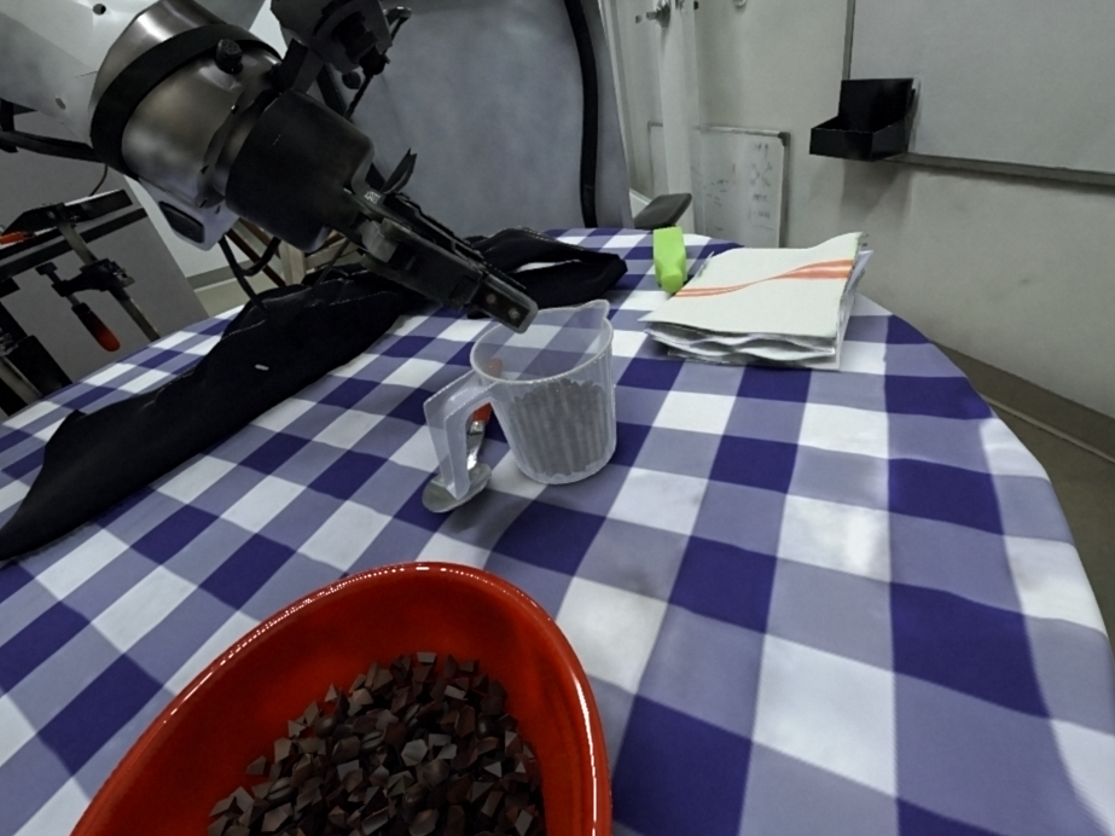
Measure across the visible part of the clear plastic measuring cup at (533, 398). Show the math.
Physical span ≈ 10.6 cm
Opposite edges: (425, 415), (613, 386)
Span in the image = sqrt((613 - 425)^2 + (415 - 386)^2) = 190 px
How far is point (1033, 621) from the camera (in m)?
0.20
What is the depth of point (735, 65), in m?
1.74
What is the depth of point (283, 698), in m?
0.20
